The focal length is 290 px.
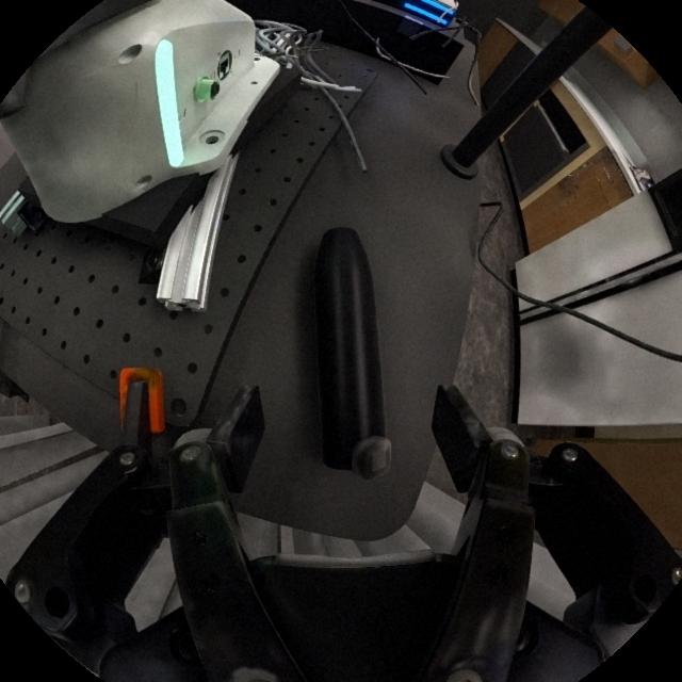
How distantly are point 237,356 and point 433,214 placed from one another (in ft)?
0.689

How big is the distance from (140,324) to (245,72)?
21.1cm

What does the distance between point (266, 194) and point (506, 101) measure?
0.232 m

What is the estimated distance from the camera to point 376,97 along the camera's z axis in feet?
0.865

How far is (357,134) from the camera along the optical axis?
0.240m

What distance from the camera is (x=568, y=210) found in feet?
3.502

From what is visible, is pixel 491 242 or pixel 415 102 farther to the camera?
pixel 491 242

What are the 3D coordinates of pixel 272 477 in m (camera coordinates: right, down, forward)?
(-0.045, 0.089, 0.169)

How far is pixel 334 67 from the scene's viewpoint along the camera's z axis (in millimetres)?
240

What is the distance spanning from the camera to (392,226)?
22.6cm

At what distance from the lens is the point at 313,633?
0.088 ft

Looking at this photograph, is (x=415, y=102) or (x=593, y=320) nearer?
(x=593, y=320)

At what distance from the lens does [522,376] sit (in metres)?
1.164

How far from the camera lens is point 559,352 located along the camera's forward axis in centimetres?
96.7

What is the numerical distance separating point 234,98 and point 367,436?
0.242 m

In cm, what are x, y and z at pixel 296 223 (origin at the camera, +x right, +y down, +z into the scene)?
(-3.4, -9.0, 20.4)

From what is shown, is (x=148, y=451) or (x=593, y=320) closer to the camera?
(x=148, y=451)
